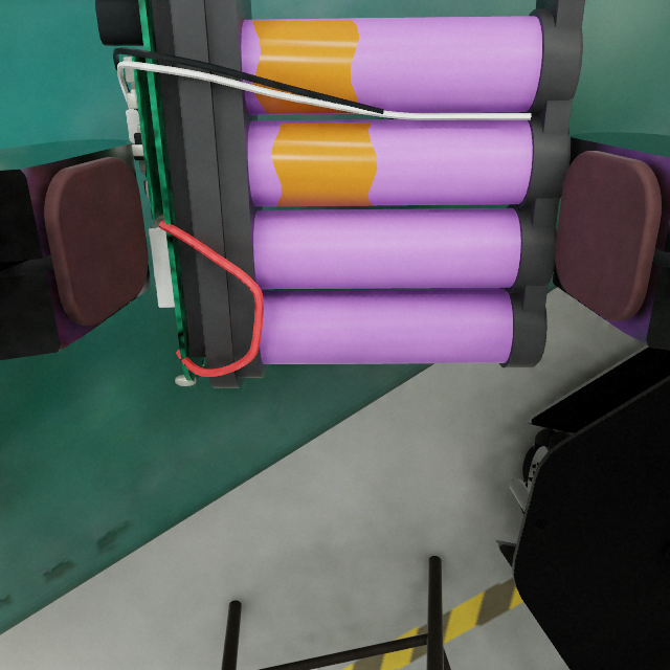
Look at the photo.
The spot at pixel (544, 43) appears at a camera distance of 12.5cm.
The camera depth at the purple battery pack seen at (209, 285) is 14.3cm.
The depth of the spot at pixel (508, 75) is 12.8cm.
The spot at pixel (360, 341) lies at a distance from the purple battery pack seen at (209, 285) of about 3.8cm.
